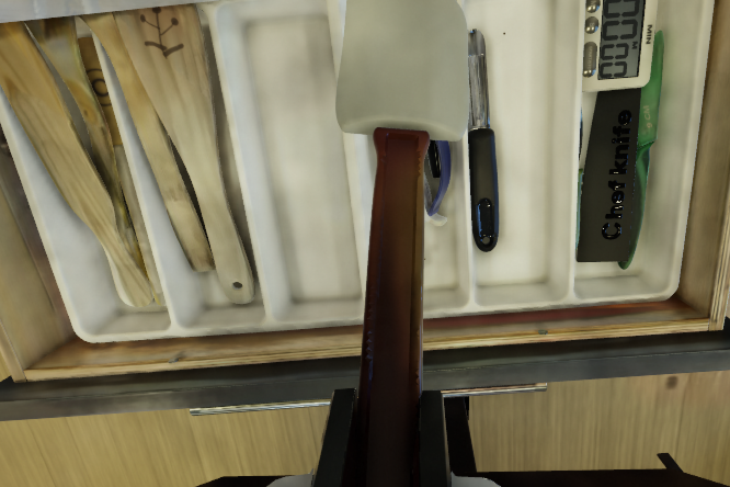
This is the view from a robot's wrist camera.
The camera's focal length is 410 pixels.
[request] Give the lateral move that would center the gripper on the open drawer @ (643,351). [millimetres]
[reply] right by 194 millimetres
[request] Estimate the left/right move needed to align the gripper with the kitchen utensil @ (64,33). [millimetres]
[reply] left by 255 millimetres
[request] Report the depth value at the wooden spatula @ (70,171). [millimetres]
[reply] 356 millimetres
[request] Would you say the end effector should go up or down, in its camera view, to point directly at the kitchen utensil @ (64,33)?
[reply] up
[request] In the wrist camera image, what side-to-side and up-down translation aligns the tool tip with the wooden spatula @ (70,171), in millimetres?
[reply] left by 289 millimetres, up by 21 millimetres
[request] distance from fingertips to the wooden utensil @ (175,185), in millimetres?
[reply] 339 millimetres
[request] Left or right of the gripper: the green knife @ (638,211)?
[reply] right
[request] Camera distance of the open drawer @ (643,351), in millimetres?
[reply] 326 millimetres
